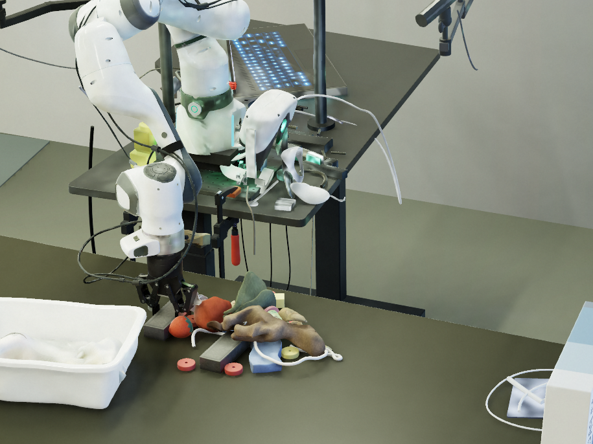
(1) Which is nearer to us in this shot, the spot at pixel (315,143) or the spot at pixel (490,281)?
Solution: the spot at pixel (315,143)
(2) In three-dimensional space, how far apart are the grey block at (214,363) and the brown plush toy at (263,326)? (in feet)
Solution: about 0.4 ft
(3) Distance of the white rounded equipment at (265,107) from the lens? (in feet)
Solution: about 15.0 ft
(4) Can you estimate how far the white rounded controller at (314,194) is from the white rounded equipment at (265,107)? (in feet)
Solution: about 0.7 ft
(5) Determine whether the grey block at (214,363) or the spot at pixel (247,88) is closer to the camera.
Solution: the grey block at (214,363)
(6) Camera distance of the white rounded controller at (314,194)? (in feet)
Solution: about 15.1 ft
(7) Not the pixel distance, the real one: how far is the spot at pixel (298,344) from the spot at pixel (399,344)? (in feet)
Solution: about 0.7 ft
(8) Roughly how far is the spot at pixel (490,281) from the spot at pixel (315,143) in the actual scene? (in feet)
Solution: about 4.4 ft
